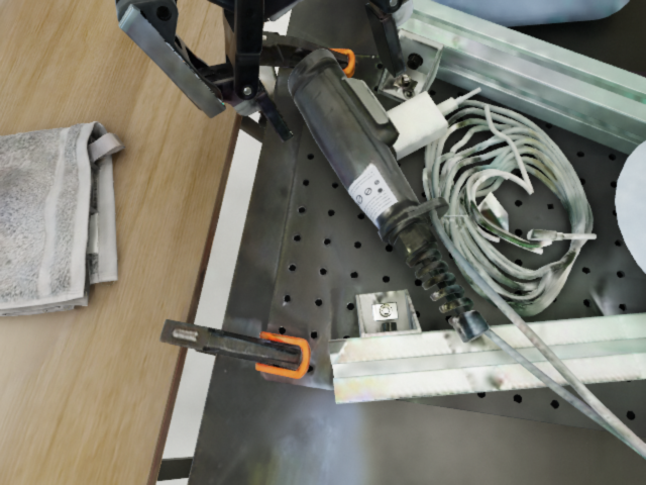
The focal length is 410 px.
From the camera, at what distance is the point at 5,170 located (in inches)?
15.08

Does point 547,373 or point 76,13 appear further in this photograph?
point 76,13

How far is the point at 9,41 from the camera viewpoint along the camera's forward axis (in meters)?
0.454

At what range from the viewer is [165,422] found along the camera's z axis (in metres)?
0.326

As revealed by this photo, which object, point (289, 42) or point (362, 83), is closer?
point (362, 83)

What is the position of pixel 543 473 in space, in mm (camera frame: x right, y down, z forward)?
(155, 162, 288)

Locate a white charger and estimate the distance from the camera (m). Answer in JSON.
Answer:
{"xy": [408, 119], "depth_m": 0.341}

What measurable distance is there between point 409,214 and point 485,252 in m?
0.072

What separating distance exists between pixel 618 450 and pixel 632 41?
1.182 ft

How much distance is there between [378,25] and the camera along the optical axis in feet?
0.716

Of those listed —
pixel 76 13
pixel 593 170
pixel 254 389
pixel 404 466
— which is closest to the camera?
pixel 404 466

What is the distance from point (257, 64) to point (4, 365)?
1.106ft

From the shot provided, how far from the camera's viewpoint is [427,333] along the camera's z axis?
0.270m

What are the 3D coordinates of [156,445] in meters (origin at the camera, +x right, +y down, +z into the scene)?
(-0.128, 0.157, 0.318)

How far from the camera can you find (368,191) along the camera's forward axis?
11.62 inches

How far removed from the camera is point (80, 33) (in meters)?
0.449

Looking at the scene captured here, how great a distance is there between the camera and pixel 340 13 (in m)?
0.423

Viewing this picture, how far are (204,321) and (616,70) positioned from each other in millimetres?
974
